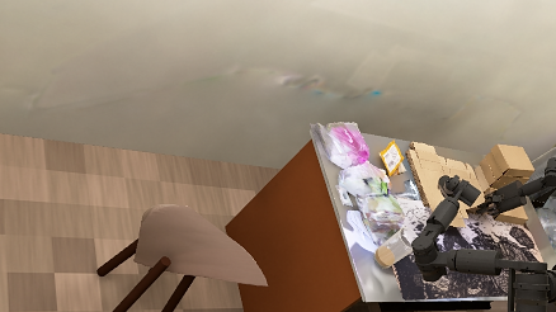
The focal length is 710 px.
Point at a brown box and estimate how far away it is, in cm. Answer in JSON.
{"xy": [514, 156], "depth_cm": 303.4}
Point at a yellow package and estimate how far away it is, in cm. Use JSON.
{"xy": [387, 155], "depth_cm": 271.8}
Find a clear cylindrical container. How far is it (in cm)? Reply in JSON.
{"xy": [395, 244], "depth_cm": 232.1}
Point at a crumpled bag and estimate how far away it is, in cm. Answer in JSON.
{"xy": [375, 214], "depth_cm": 247.7}
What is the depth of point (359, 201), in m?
2.476
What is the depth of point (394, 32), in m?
2.827
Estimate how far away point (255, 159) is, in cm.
334.5
